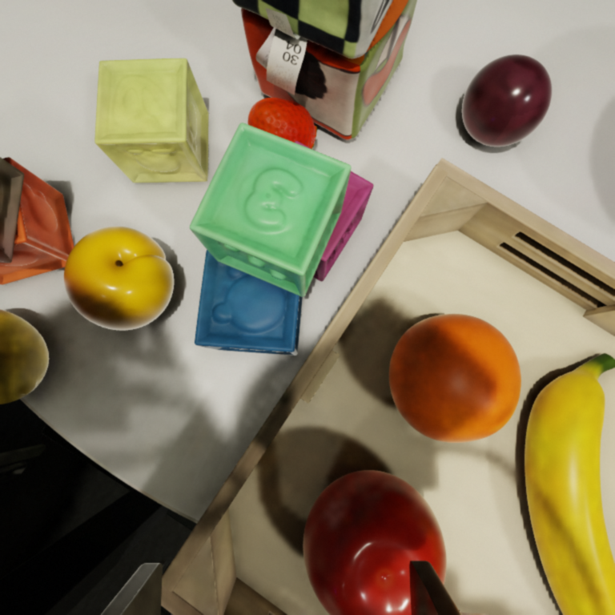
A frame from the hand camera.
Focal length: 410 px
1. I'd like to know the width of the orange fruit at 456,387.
About 6.7 centimetres.
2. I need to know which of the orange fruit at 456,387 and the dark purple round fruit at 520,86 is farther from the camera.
Probably the dark purple round fruit.
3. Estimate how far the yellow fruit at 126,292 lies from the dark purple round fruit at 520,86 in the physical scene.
My estimate is 26.2 centimetres.
